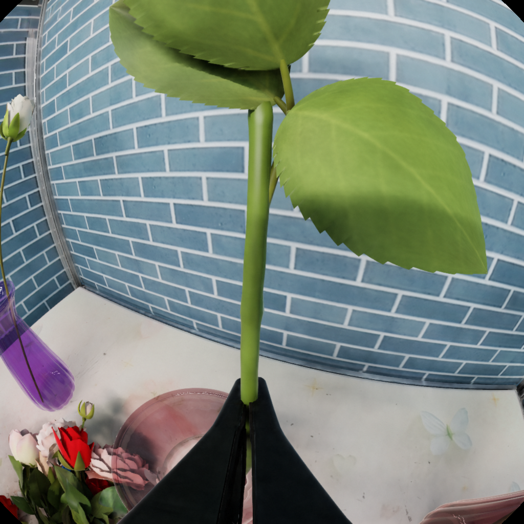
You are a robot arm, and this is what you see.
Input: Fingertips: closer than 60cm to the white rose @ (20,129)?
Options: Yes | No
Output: Yes
